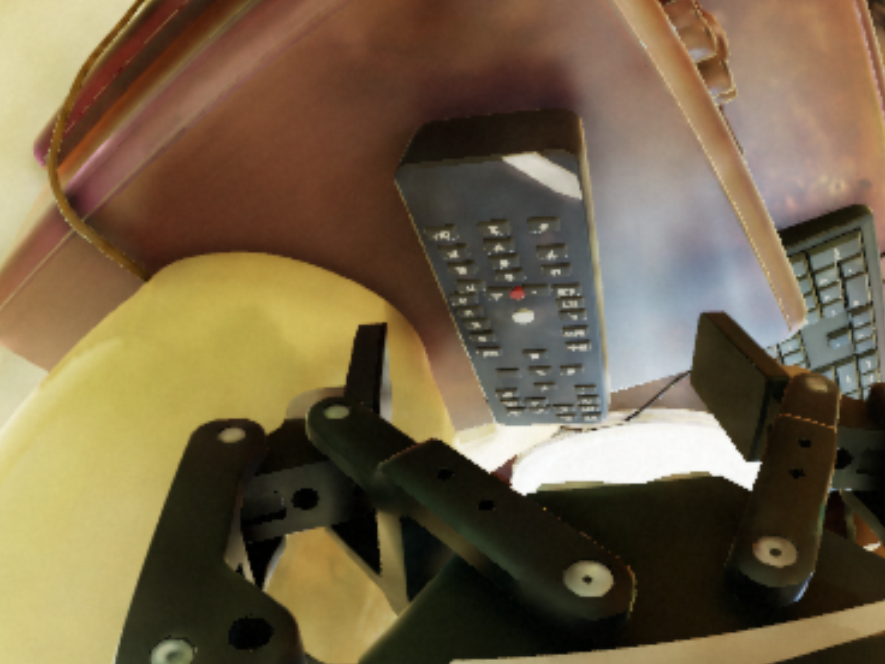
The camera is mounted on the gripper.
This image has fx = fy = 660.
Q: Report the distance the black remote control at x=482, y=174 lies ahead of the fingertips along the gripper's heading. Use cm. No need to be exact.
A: 2 cm from the fingertips.
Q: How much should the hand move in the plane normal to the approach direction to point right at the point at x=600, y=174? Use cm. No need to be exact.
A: It's 3 cm to the right and 3 cm up.
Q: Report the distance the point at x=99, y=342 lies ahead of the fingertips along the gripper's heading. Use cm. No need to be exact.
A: 3 cm from the fingertips.
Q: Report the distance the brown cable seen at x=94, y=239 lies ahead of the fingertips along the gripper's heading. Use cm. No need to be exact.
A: 8 cm from the fingertips.
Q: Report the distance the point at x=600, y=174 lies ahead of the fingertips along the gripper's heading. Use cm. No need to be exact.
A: 5 cm from the fingertips.
